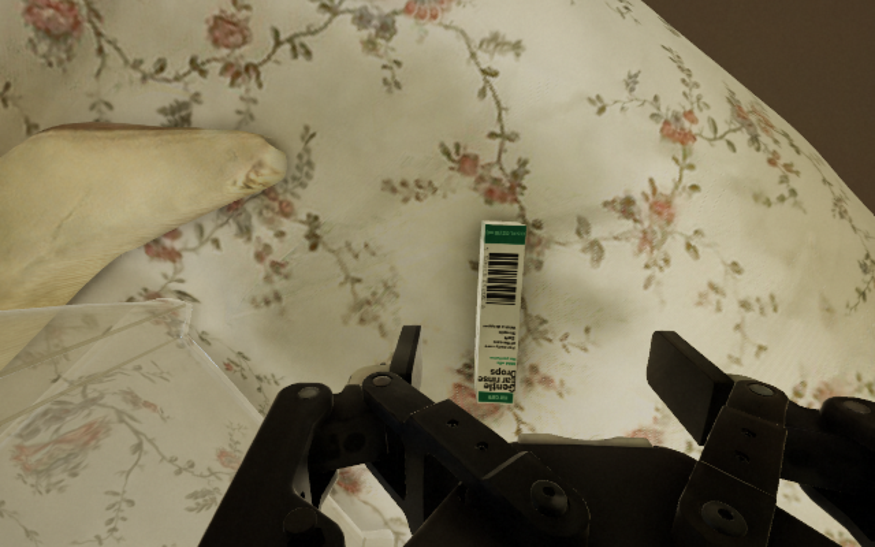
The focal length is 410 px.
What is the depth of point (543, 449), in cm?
8.9
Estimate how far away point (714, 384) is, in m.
0.115
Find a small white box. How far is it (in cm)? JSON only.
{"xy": [495, 358], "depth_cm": 22.7}
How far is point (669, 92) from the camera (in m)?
0.245
